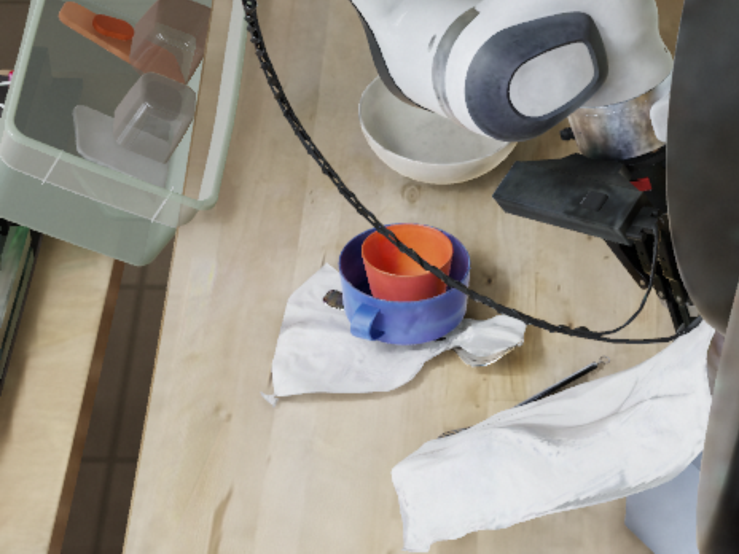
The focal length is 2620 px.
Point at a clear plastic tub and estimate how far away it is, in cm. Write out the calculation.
Location: (166, 113)
Opposite edges: (135, 152), (171, 79)
Span in the image = √((171 − 135)² + (152 − 79)²) = 81 px
Physical span ≈ 7.5 cm
Distance = focal length × physical span ÷ span in the image = 2620 × 7.5 ÷ 81 = 242.6 cm
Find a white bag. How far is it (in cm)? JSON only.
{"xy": [532, 467], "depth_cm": 185.3}
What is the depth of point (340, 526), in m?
1.965
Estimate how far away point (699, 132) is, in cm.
119.9
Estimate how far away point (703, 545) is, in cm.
93.5
